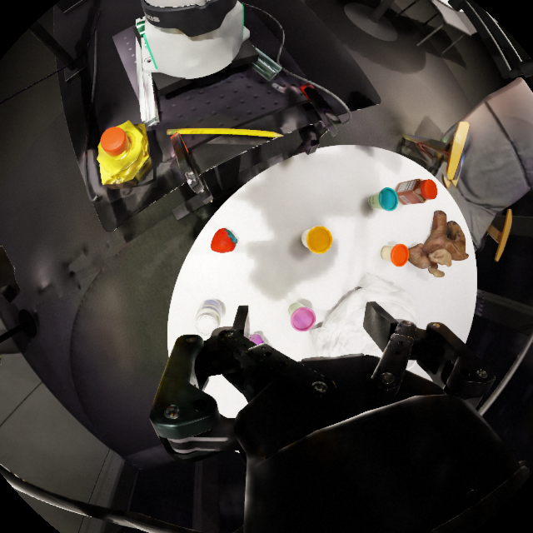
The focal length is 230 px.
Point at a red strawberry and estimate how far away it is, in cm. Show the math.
Position in the image: (224, 236)
Edge pixels: (218, 253), (229, 230)
Span in pixels = sqrt((229 - 218)^2 + (253 - 230)^2) = 25 px
Actual span: about 4.5 cm
Depth = focal length * actual span / span in pixels = 230 * 4.5 / 25 = 41.4 cm
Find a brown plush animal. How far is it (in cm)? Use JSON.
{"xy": [435, 253], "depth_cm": 45.5}
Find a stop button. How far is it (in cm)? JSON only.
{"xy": [121, 158], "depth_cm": 24.3}
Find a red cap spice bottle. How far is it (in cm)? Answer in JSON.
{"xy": [403, 190], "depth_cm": 44.2}
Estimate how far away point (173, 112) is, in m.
0.302
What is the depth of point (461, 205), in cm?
92.1
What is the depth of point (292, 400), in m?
0.072
